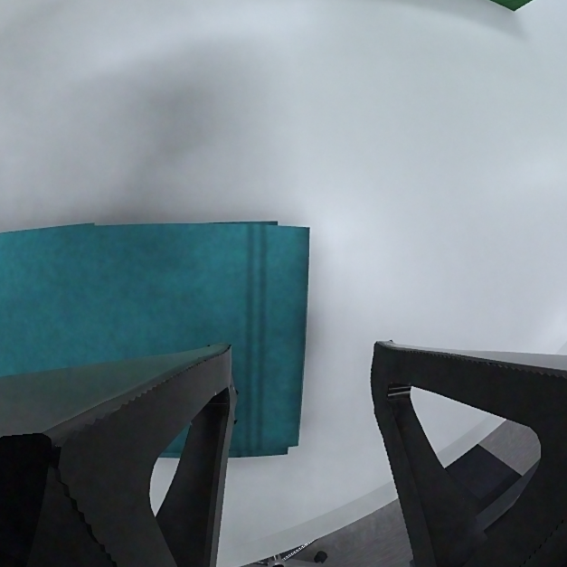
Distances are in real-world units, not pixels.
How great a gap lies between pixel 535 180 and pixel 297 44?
16.0cm

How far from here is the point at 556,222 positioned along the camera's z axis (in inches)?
6.08

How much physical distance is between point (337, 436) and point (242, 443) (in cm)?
5.0

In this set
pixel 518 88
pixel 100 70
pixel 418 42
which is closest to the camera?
pixel 100 70

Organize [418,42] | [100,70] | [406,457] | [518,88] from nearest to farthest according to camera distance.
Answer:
[406,457], [100,70], [418,42], [518,88]

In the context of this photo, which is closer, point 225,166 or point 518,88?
point 225,166

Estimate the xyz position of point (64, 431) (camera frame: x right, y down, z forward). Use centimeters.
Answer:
(-1.2, 0.8, 1.3)

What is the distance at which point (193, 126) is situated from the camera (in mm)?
101

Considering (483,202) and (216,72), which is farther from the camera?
(483,202)

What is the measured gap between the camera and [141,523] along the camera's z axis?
1.9 cm

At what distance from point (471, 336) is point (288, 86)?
0.468 feet

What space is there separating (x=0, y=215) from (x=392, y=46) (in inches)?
7.37

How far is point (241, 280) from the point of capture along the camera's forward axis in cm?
9.3

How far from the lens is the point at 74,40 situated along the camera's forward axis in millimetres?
84

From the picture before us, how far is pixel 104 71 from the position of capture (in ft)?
0.29

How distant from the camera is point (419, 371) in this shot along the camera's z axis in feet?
0.19

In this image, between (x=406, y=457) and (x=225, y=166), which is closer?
(x=406, y=457)

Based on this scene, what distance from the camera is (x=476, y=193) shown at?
5.23 inches

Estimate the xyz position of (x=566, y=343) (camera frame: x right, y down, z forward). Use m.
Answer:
(0.223, 0.040, 0.172)

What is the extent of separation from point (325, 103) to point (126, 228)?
0.09 metres

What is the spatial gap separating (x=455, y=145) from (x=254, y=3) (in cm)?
11.3

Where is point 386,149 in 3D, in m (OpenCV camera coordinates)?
(0.044, -0.056, 0.119)

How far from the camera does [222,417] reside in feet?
0.21
